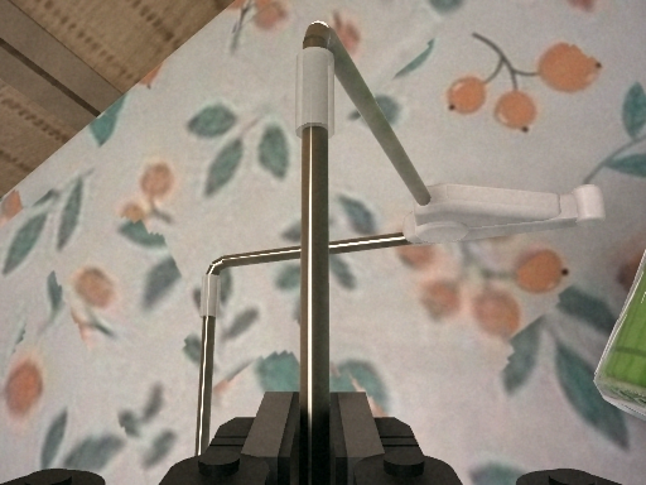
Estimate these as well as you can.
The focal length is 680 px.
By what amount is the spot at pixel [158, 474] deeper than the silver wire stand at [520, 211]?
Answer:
12.3 cm
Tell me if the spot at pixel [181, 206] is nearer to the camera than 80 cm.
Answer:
yes
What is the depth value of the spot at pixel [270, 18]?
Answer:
42.6 cm
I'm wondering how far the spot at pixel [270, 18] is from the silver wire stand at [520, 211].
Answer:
25.6 cm
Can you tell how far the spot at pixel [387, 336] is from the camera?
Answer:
33.2 cm
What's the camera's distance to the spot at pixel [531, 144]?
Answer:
33.6 cm
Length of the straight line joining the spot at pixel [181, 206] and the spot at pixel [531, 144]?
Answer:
20.1 cm
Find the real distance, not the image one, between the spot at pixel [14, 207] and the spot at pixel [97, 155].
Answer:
6.9 cm
